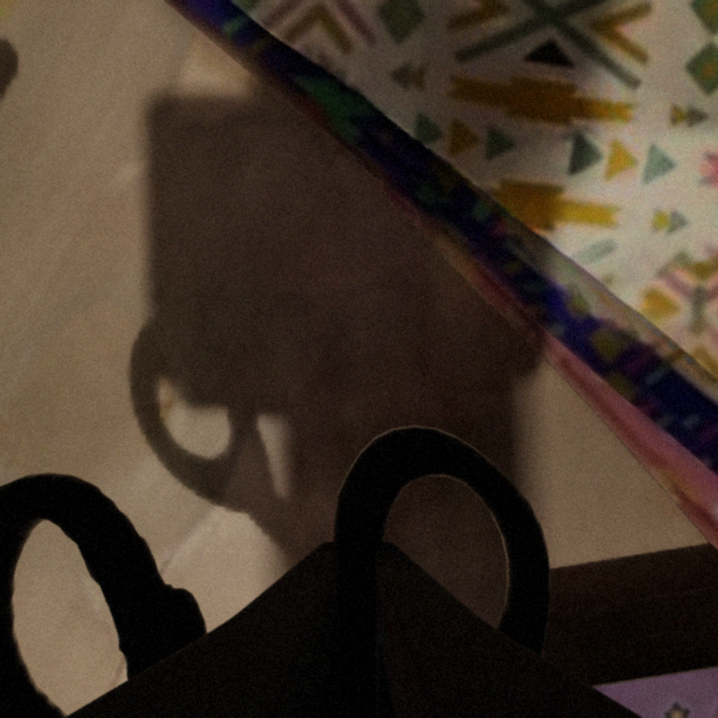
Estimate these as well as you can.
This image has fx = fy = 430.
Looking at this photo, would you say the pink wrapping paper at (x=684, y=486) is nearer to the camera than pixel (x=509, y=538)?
No
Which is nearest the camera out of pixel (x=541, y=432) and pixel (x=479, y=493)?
pixel (x=479, y=493)
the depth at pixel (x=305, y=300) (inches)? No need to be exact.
5
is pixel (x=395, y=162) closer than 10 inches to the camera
Yes
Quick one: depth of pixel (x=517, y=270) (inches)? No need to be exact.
5
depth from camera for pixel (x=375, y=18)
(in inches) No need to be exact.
4
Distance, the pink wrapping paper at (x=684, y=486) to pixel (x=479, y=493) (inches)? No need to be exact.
4
